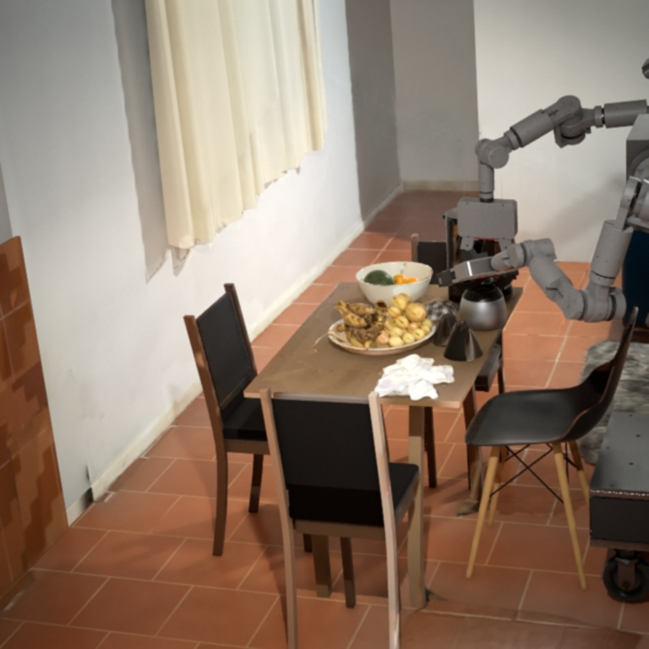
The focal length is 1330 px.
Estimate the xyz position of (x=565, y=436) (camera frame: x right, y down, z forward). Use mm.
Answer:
(690, 320, 3795)

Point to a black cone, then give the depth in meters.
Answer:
[467,351], 3.779 meters

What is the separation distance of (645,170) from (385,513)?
110.8cm

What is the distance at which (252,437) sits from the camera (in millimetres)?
4104

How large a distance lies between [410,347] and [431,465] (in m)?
0.85

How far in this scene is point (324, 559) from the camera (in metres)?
3.96

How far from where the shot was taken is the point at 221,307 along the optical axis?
4205 millimetres

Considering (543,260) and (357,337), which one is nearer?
(543,260)

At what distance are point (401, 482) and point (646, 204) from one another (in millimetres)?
1062

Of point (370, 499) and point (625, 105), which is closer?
point (370, 499)

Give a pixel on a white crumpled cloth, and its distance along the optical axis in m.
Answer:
(402, 374), 3.684 m

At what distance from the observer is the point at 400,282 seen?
4330 millimetres

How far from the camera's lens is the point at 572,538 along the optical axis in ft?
12.88

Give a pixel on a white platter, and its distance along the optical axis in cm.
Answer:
(342,341), 398.3 cm

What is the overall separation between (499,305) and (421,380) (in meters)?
0.48

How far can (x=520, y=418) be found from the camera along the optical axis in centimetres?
405.3

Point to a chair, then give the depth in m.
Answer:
[320,454], 3.497 m

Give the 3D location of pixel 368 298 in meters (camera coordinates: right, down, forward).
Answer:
(0.141, -0.083, 4.289)

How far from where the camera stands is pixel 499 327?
399.7 cm

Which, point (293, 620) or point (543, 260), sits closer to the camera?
point (543, 260)

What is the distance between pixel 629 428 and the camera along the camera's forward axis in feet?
13.07
